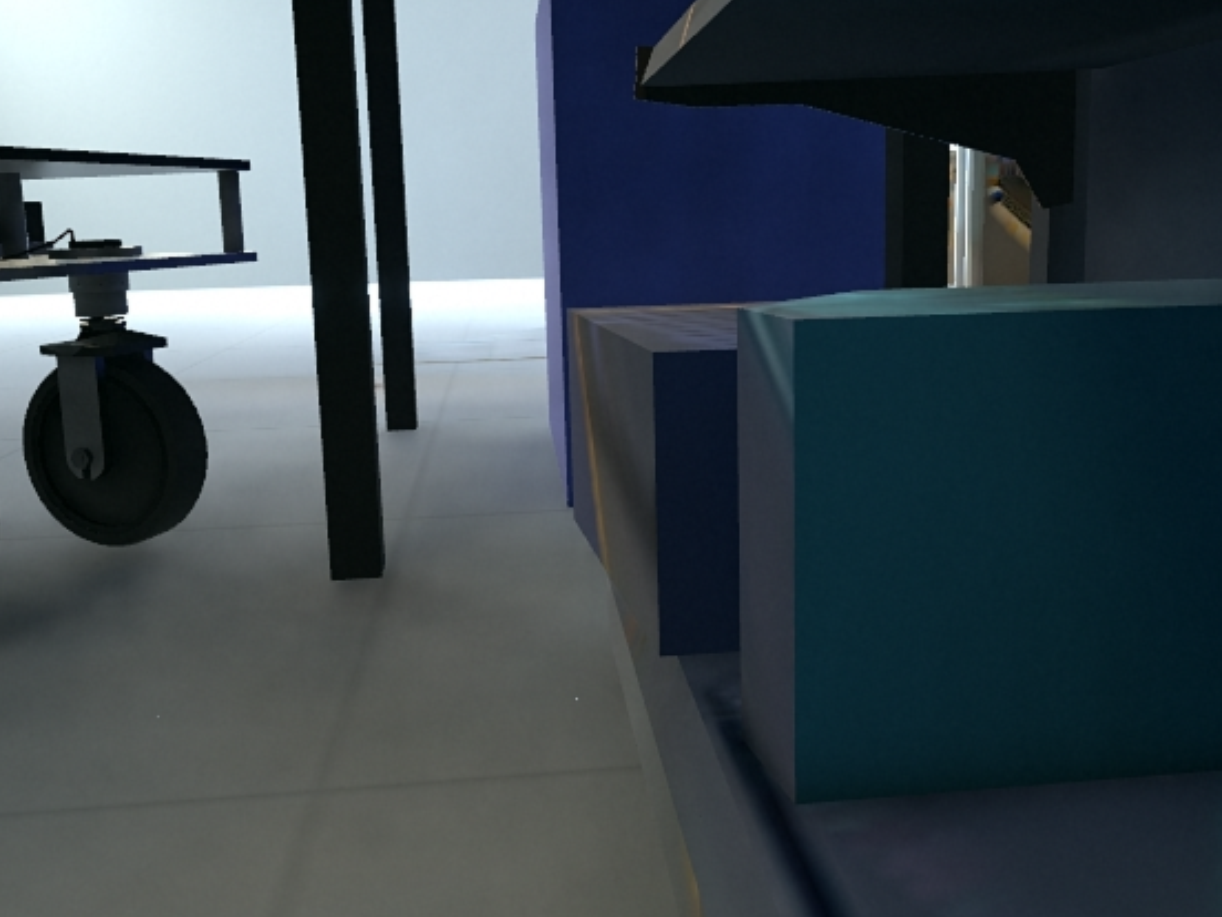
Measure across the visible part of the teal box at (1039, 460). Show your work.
True size ≈ 14.0 cm
Edges: (1034, 283), (1050, 783)
Size in pixels = √((1050 − 1034)² + (783 − 283)²) = 500 px
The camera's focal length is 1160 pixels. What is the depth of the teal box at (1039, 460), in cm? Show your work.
Distance = focal length × true size / size in pixels = 1160 × 14.0 / 500 = 32.5 cm
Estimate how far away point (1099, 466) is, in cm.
30.5
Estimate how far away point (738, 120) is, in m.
1.223
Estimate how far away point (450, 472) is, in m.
1.454
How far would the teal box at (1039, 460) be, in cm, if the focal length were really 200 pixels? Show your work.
Distance = focal length × true size / size in pixels = 200 × 14.0 / 500 = 5.6 cm
